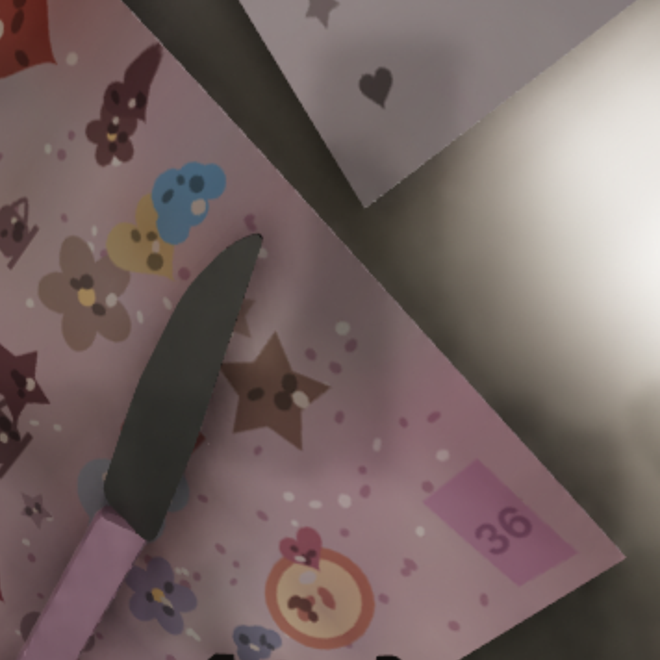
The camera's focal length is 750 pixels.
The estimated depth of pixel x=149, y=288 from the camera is 18.4 centimeters.
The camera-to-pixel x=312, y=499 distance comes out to 18.1 centimeters.
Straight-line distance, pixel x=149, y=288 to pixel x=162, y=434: 3.6 centimeters.
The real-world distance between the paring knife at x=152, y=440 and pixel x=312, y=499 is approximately 4.2 centimeters.
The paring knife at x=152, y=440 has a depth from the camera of 18.4 centimeters.
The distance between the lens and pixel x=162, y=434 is 18.3 centimeters.
